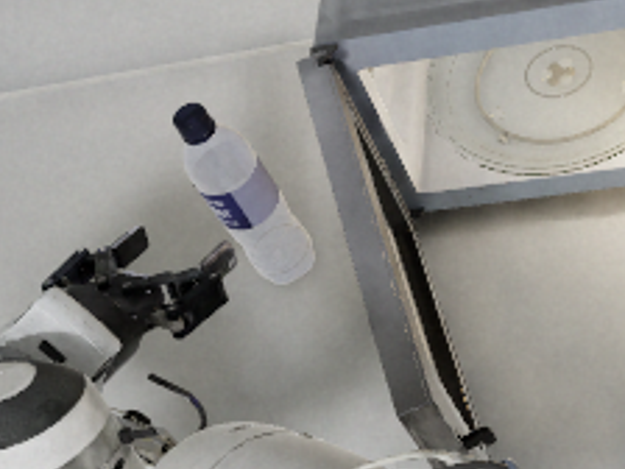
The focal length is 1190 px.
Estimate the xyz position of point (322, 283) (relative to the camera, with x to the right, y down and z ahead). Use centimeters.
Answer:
(1.1, 4.8, 117.9)

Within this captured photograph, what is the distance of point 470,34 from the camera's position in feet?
3.17

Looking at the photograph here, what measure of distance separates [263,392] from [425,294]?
0.612 feet

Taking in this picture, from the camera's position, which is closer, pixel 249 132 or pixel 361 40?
pixel 361 40

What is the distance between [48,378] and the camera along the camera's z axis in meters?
0.79

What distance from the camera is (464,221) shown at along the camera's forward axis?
1.16 m

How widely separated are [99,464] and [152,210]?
56.3 cm

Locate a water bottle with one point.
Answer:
(238, 202)

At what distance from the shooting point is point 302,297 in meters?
1.18

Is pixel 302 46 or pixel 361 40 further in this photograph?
pixel 302 46

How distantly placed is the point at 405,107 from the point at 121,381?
0.38 metres

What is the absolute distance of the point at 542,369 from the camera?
102.9cm

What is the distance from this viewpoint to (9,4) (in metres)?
1.40

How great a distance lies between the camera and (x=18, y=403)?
0.77 metres

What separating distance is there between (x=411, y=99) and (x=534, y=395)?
1.080ft

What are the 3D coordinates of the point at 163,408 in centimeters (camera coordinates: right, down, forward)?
(-13.9, 16.6, 116.0)

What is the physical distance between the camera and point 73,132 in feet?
4.73
